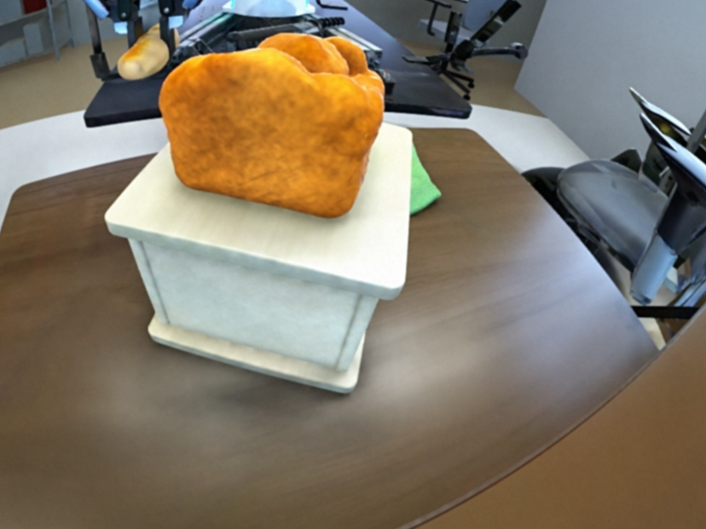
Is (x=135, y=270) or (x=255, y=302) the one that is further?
(x=135, y=270)

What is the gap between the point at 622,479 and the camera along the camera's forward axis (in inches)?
3.98

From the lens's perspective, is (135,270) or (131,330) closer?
(131,330)

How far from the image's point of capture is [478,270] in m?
0.340

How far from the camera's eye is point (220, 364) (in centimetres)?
23.6

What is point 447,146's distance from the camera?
48.6 centimetres

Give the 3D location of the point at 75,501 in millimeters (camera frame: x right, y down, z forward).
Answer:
(-163, 141, 151)

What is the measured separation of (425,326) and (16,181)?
199.1 centimetres

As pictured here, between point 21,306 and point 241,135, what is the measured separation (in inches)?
9.82

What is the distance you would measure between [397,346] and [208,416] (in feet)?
0.461

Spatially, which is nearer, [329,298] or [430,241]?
[329,298]

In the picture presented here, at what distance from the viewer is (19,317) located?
0.709 ft

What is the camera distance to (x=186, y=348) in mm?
231

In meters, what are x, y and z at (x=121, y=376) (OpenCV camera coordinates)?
(-0.153, 0.074, 0.212)

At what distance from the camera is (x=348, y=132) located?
14.1 centimetres

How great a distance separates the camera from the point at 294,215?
17.8 centimetres

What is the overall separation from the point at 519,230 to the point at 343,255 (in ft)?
0.983
